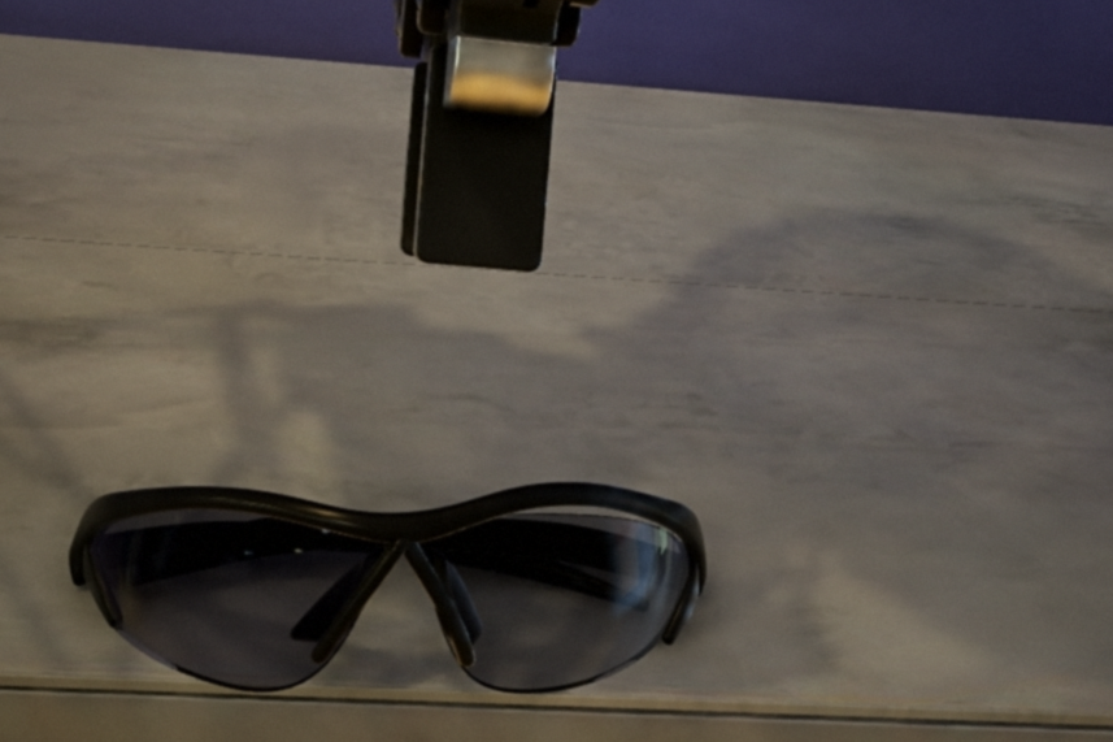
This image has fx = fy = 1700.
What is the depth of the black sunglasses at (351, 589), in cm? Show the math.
True span: about 13.0 cm
Edges: (90, 592), (703, 586)
Span in the image = sqrt((703 - 90)^2 + (592 - 586)^2) = 613 px
Distance = focal length * true span / span in the image = 1700 * 13.0 / 613 = 36.1 cm
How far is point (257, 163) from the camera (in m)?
0.61
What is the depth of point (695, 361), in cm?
50.2
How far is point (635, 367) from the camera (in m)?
0.49
